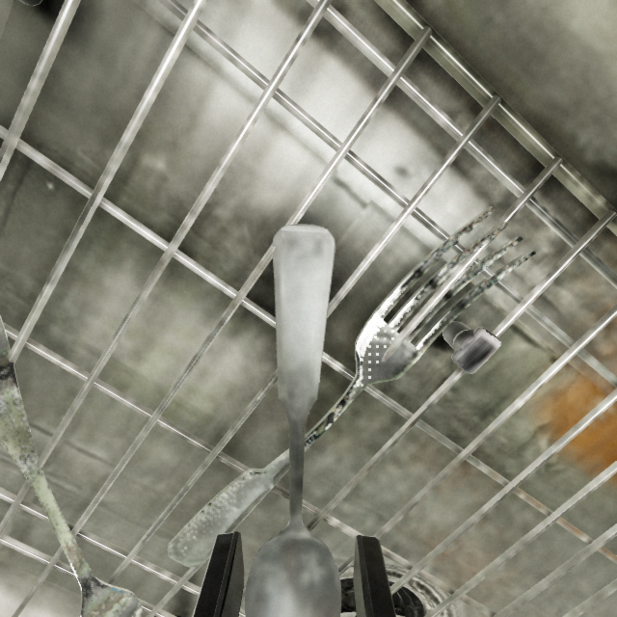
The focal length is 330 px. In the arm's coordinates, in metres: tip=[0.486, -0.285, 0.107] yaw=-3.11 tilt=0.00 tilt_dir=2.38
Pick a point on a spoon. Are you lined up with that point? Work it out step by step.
Spoon: pixel (304, 566)
Spot straight below the gripper: (299, 498)
Offset right in the image ≈ 0.001 m
Offset up in the image ≈ -0.051 m
Image right, in the arm's axes = (cos(yaw), sin(yaw)) = (cos(-3.11), sin(-3.11)) = (-1.000, -0.032)
Image up, in the arm's axes = (-sin(yaw), cos(yaw)) = (0.032, -1.000)
Move = offset right × image right + offset up × image up = 0.001 × (-1.000, -0.032) + (-0.051) × (0.032, -1.000) = (-0.003, 0.051) m
New position = tip + move = (0.486, -0.285) + (-0.003, 0.051) = (0.483, -0.234) m
Length of the move = √((-0.003)² + 0.051²) = 0.051 m
Lined up (within 0.02 m)? 0.051 ≥ 0.02, so no
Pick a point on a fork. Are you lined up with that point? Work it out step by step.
Fork: pixel (374, 372)
Spot straight below the gripper: (299, 498)
Offset right in the image ≈ 0.027 m
Offset up in the image ≈ 0.044 m
Image right, in the arm's axes = (cos(yaw), sin(yaw)) = (cos(-3.11), sin(-3.11)) = (-1.000, -0.032)
Image up, in the arm's axes = (-sin(yaw), cos(yaw)) = (0.032, -1.000)
Move = offset right × image right + offset up × image up = 0.027 × (-1.000, -0.032) + 0.044 × (0.032, -1.000) = (-0.026, -0.045) m
New position = tip + move = (0.486, -0.285) + (-0.026, -0.045) = (0.460, -0.330) m
Length of the move = √((-0.026)² + (-0.045)²) = 0.052 m
Lined up (within 0.02 m)? 0.052 ≥ 0.02, so no
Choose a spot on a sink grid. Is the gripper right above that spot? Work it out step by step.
Sink grid: pixel (465, 356)
Spot straight below the gripper: (299, 498)
Offset right in the image ≈ 0.059 m
Offset up in the image ≈ 0.050 m
Image right, in the arm's axes = (cos(yaw), sin(yaw)) = (cos(-3.11), sin(-3.11)) = (-1.000, -0.032)
Image up, in the arm's axes = (-sin(yaw), cos(yaw)) = (0.032, -1.000)
Move = offset right × image right + offset up × image up = 0.059 × (-1.000, -0.032) + 0.050 × (0.032, -1.000) = (-0.057, -0.052) m
New position = tip + move = (0.486, -0.285) + (-0.057, -0.052) = (0.429, -0.337) m
Length of the move = √((-0.057)² + (-0.052)²) = 0.077 m
Lined up (within 0.02 m)? 0.077 ≥ 0.02, so no
